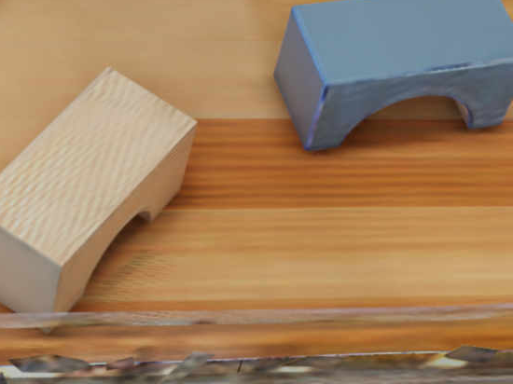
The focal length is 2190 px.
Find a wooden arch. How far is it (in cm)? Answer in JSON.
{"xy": [120, 125], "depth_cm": 55.9}
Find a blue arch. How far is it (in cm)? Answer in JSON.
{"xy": [335, 56], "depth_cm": 58.7}
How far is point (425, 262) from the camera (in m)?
0.587
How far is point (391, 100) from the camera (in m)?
0.595
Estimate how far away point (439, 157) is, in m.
0.612
